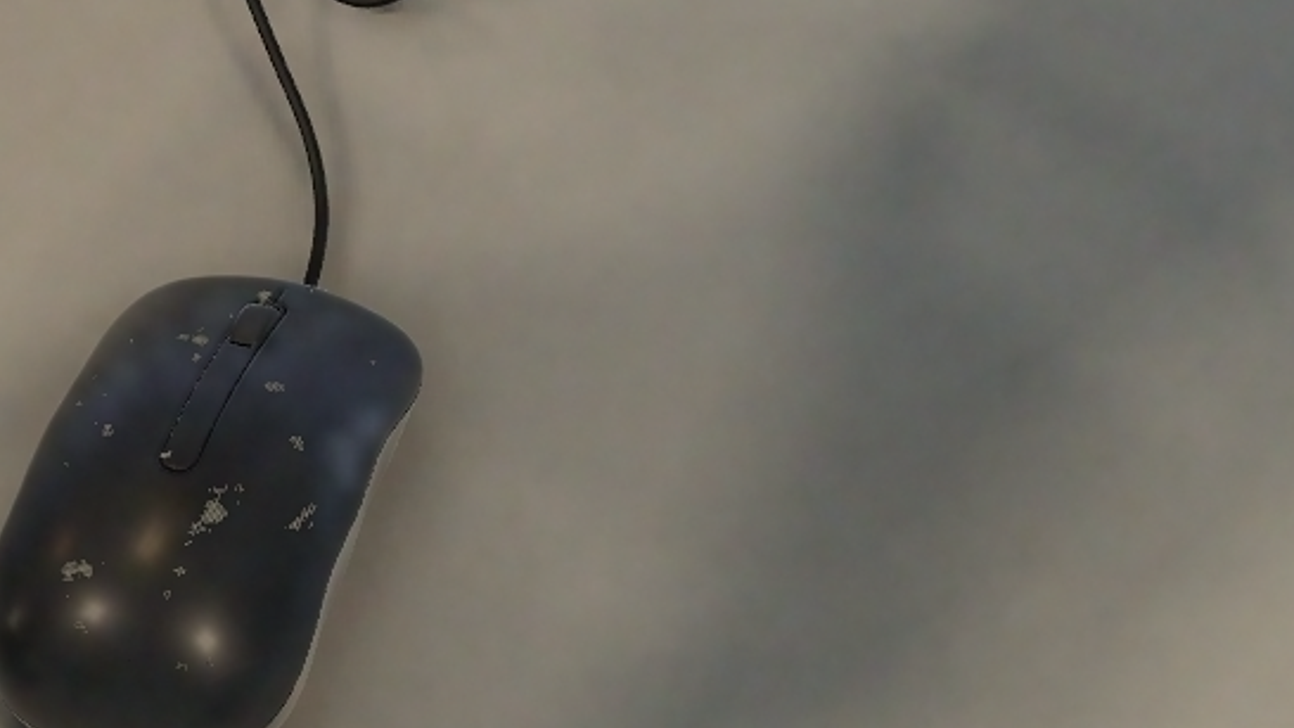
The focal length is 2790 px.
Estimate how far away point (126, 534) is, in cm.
50.0
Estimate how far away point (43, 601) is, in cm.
49.8
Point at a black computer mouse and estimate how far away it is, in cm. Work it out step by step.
Position in the image: (247, 522)
Endpoints: (30, 455), (343, 577)
Size in the image = sqrt((343 - 30)^2 + (577 - 455)^2) = 336 px
Actual size: about 6.2 cm
Depth = focal length * actual size / size in the image = 2790 * 6.2 / 336 = 51.5 cm
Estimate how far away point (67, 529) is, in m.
0.503
